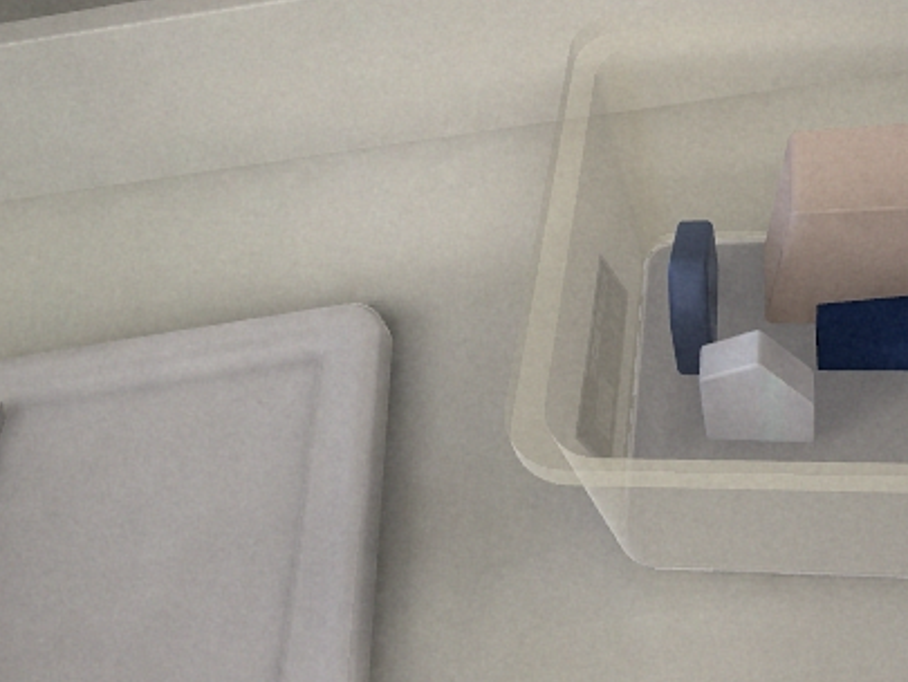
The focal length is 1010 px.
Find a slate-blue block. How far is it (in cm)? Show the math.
Pixel: (693, 281)
Endpoints: (693, 219), (693, 374)
Span in pixels = 374 - 219 = 155 px
Actual span ≈ 6.4 cm
Depth = focal length · actual span / span in pixels = 1010 · 6.4 / 155 = 41.7 cm
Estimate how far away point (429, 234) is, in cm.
50.7
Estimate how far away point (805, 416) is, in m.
0.38
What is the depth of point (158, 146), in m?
0.55
